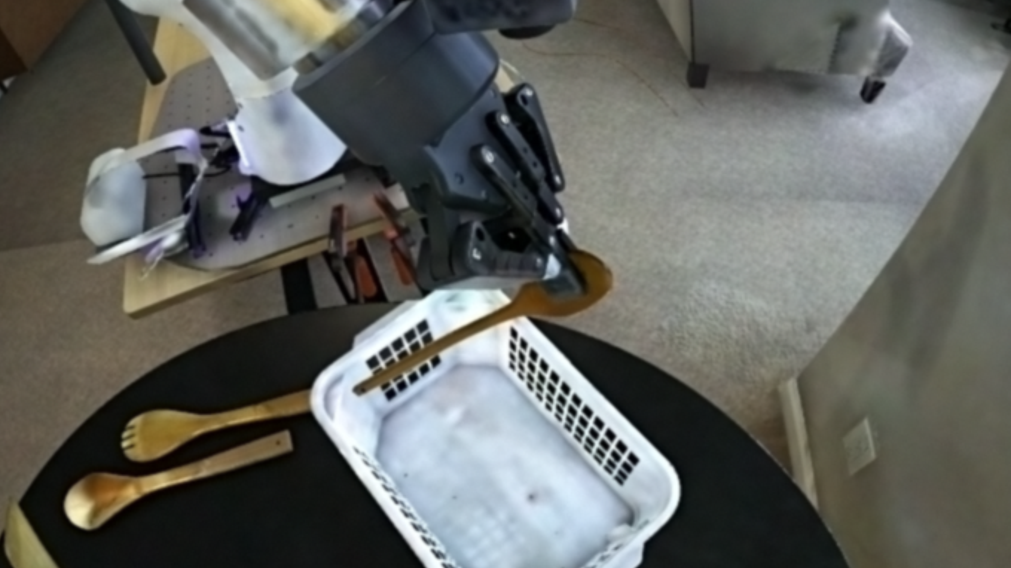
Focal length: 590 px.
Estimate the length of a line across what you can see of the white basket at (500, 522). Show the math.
Actual size ≈ 19.0 cm
Edges: (397, 527), (590, 385)
Size in the image = √((590 − 397)² + (527 − 385)²) = 240 px
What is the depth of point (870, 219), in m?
1.508
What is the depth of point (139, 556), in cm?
55.6
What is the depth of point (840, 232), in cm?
150.0
